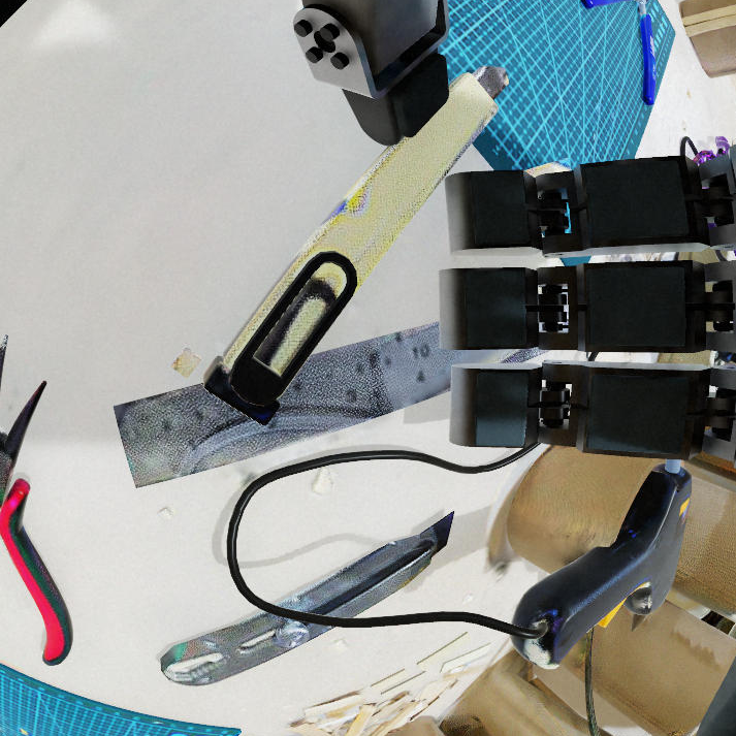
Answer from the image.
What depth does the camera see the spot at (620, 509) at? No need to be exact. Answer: The camera is 0.12m from the spot at (620, 509).
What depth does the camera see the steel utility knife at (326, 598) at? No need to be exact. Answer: The camera is 0.13m from the steel utility knife at (326, 598).
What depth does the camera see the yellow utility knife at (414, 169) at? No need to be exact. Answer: The camera is 0.10m from the yellow utility knife at (414, 169).
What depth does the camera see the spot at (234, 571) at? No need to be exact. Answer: The camera is 0.11m from the spot at (234, 571).
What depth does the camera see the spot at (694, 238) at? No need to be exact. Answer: The camera is 0.08m from the spot at (694, 238).
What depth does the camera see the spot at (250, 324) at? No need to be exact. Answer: The camera is 0.09m from the spot at (250, 324).
